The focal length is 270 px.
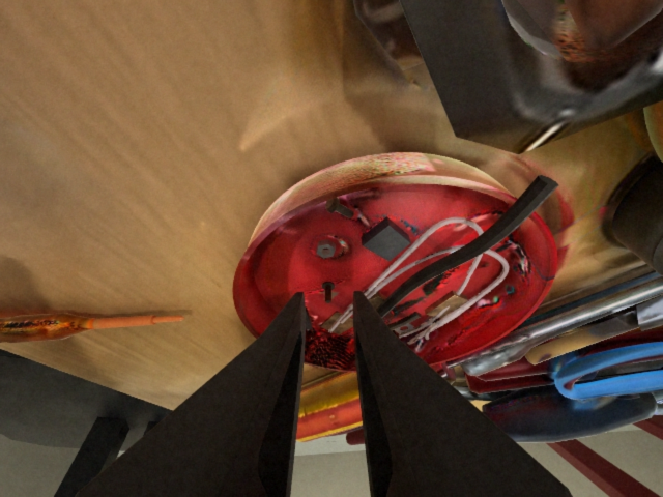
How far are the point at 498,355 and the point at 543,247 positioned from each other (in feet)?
0.27

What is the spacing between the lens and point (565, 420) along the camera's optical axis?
0.15 metres

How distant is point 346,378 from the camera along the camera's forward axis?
0.564ft

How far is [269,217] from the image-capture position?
0.08 meters

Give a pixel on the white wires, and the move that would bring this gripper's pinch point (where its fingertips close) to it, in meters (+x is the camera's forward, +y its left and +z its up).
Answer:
[436, 226], offset (-0.016, -0.037, 0.030)

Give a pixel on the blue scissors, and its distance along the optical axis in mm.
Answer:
(608, 357), 130 mm

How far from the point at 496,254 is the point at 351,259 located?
55 millimetres

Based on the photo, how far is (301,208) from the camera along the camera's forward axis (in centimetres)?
6.9

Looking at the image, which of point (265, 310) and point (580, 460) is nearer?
point (265, 310)

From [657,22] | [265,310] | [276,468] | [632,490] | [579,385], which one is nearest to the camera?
[657,22]

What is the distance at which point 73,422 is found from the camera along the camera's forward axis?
0.57 metres

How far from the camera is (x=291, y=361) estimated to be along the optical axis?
0.301ft

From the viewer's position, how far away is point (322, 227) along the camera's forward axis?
3.72 inches

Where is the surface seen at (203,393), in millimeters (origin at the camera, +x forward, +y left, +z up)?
(51, 24, -28)

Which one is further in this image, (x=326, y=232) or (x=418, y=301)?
(x=418, y=301)

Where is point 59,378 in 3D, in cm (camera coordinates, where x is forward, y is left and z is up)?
(40.9, 41.6, -19.9)

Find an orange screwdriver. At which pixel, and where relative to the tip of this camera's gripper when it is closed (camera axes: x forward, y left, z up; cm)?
[33,330], offset (1.6, 13.7, -1.6)

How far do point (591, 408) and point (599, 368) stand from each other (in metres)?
0.04

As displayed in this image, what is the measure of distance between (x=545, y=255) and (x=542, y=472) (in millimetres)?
68

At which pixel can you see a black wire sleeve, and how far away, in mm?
(520, 205), 66 mm

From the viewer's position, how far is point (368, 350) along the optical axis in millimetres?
69
